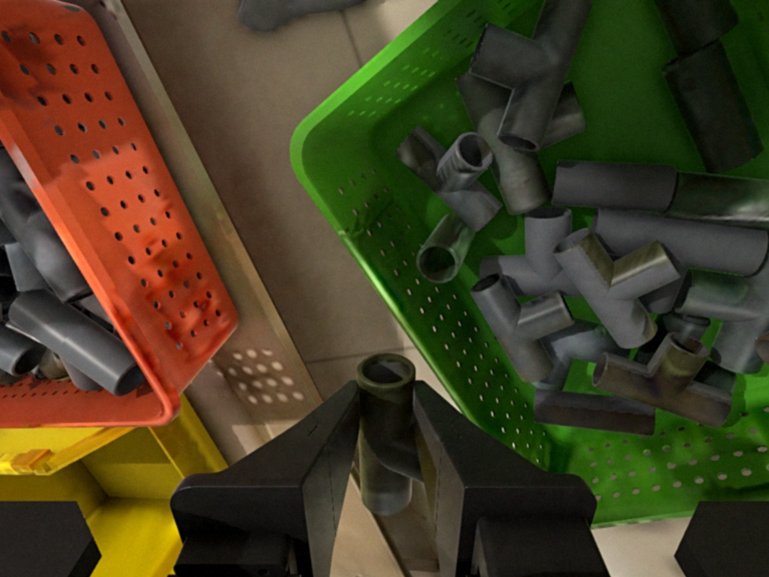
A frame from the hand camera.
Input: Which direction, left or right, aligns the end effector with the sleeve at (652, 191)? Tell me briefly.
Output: Right, that's it.
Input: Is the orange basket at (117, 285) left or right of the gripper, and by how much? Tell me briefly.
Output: Approximately 12.5 cm to the left.
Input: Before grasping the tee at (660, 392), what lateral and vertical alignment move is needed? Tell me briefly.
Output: About 14.5 cm to the right and 4.9 cm down.
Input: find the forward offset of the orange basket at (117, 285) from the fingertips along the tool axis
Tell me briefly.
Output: 5.3 cm forward.
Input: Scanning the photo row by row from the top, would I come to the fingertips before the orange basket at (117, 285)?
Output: No.
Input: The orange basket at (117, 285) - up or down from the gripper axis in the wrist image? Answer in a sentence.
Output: I'd say up.
